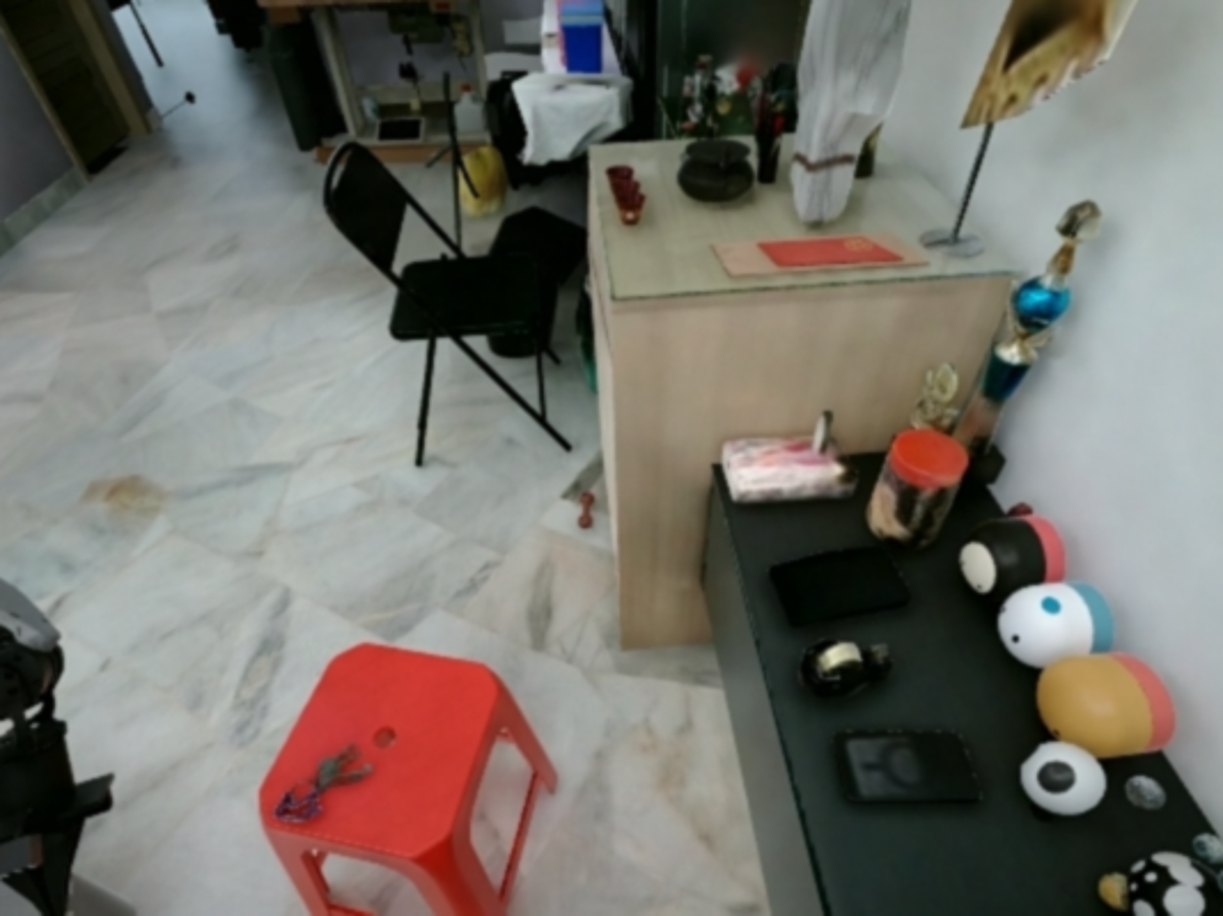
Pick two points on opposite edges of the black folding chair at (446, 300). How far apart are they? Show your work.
Actual span ≈ 44.3 cm
Opposite edges: (390, 321), (536, 268)
Span in the image = √((536 - 390)² + (321 - 268)²) = 155 px
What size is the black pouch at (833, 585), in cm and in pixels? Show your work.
Actual span ≈ 18.4 cm
Opposite edges: (775, 597), (899, 573)
Span in the image = √((899 - 775)² + (597 - 573)²) = 126 px
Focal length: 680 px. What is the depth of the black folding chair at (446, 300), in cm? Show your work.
Distance = focal length · actual span / span in the image = 680 · 44.3 / 155 = 194.3 cm
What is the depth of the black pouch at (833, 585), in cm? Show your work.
Distance = focal length · actual span / span in the image = 680 · 18.4 / 126 = 99.3 cm
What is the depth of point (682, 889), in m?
1.21
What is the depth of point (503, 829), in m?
1.29
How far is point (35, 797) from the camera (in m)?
0.58
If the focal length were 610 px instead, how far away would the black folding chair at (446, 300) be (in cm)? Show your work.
Distance = focal length · actual span / span in the image = 610 · 44.3 / 155 = 174.3 cm
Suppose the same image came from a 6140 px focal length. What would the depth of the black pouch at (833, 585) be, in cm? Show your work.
Distance = focal length · actual span / span in the image = 6140 · 18.4 / 126 = 896.6 cm
